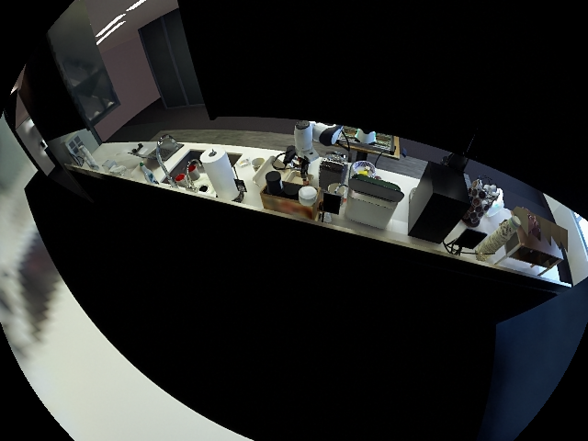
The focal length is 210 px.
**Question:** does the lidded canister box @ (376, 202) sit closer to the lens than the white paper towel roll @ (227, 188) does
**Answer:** Yes

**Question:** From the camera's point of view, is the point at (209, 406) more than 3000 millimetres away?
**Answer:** No

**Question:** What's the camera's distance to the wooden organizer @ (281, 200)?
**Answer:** 955 millimetres

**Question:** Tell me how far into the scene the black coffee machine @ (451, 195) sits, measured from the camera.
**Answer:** 724 millimetres

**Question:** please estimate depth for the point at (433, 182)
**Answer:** 770 millimetres

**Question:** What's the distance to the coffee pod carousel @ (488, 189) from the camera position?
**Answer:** 869 millimetres

